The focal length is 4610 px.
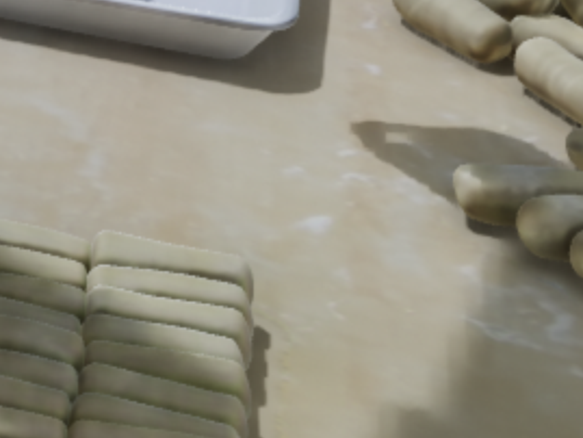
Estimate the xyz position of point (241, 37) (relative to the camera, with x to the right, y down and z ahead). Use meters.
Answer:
(-0.022, -0.080, 2.034)

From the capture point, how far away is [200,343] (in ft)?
5.68

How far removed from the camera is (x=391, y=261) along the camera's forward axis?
6.209 ft

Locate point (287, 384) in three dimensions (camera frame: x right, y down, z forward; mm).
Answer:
(-2, 64, 1771)

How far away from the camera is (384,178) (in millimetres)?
1967

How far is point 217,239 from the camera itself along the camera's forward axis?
6.160ft

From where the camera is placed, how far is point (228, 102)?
2007 millimetres

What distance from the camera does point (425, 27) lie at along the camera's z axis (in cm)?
211.5

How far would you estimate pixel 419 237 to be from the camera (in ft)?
6.30

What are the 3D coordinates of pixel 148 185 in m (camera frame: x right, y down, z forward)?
(-0.059, -0.014, 1.912)

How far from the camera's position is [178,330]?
5.696 feet

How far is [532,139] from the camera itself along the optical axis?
80.21 inches
